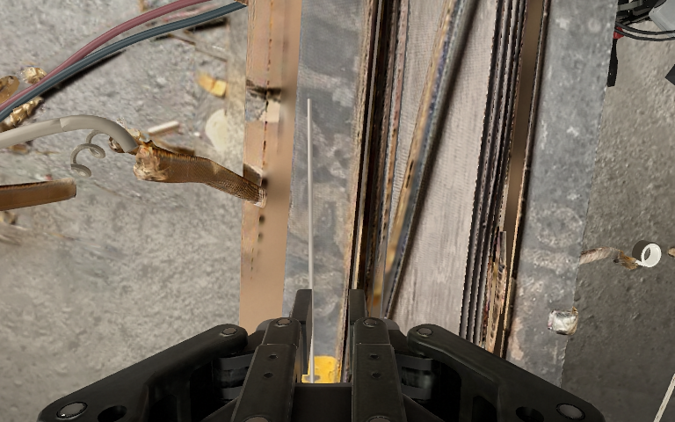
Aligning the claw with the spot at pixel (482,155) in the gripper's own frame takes 3.4 in to the right and 2.8 in up.
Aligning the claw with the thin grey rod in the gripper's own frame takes 0.5 in to the left and 0.9 in up.
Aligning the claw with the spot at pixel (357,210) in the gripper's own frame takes 0.6 in to the right and 1.5 in up.
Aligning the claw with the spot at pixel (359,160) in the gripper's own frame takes 0.7 in to the right and 2.7 in up.
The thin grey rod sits 9.0 in from the camera.
